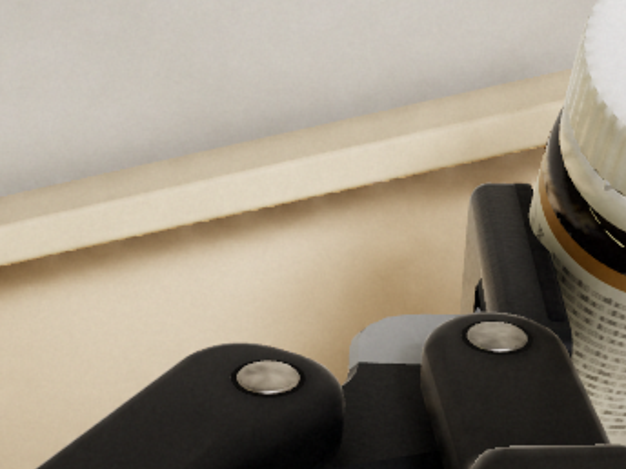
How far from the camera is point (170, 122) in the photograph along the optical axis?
0.231 meters

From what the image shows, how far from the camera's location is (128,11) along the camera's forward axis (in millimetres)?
228

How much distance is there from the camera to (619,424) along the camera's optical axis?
16.5cm

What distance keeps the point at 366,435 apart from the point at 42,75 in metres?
0.125

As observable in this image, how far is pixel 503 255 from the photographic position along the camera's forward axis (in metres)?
0.145

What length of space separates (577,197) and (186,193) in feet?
0.261

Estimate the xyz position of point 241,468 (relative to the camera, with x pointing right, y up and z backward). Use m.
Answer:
(-0.005, -0.017, -0.109)

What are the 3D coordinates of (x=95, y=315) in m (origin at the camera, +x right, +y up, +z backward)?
(-0.034, -0.013, -0.235)

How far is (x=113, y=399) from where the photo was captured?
0.238m

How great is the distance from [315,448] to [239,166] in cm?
10.0

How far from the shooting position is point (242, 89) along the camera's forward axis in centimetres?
23.0

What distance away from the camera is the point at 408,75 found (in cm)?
22.9

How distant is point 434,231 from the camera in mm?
231

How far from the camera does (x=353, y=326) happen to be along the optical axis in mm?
235

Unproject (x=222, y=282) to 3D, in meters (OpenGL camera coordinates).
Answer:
(-0.014, -0.007, -0.234)
